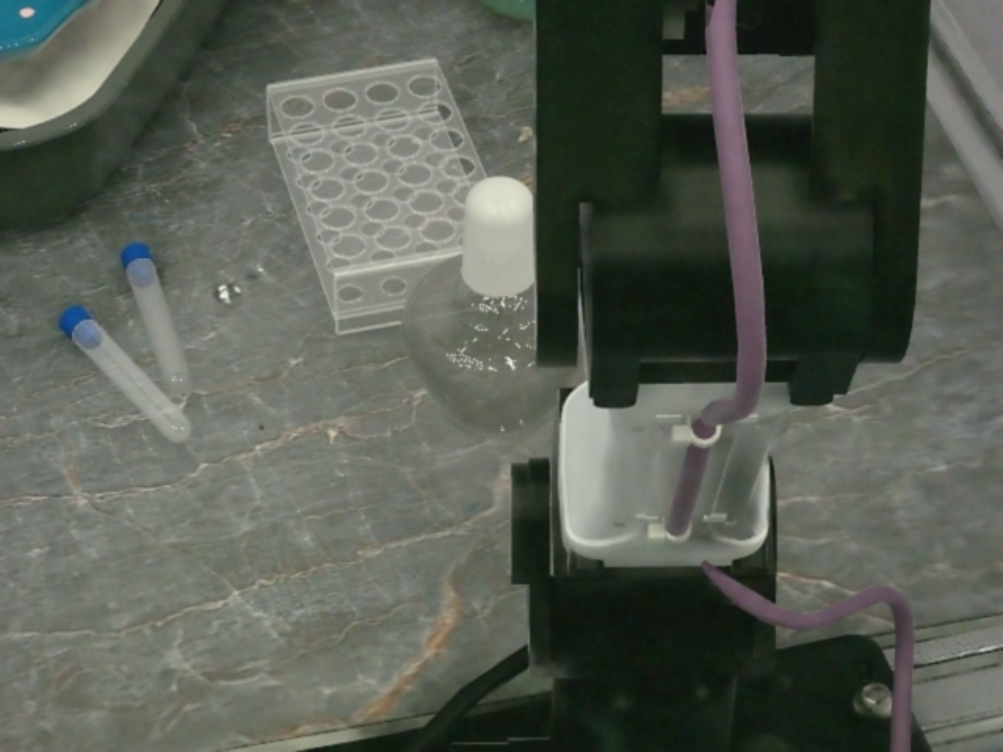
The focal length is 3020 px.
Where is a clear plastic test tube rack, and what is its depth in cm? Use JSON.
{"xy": [384, 270], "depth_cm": 122.9}
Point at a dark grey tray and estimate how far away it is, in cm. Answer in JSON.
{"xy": [93, 137], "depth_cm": 127.6}
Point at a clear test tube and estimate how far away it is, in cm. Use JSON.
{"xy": [107, 361], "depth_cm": 121.9}
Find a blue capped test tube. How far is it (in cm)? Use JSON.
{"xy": [177, 379], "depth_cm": 121.3}
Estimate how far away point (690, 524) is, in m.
0.894
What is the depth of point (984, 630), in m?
1.130
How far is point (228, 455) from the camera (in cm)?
119.6
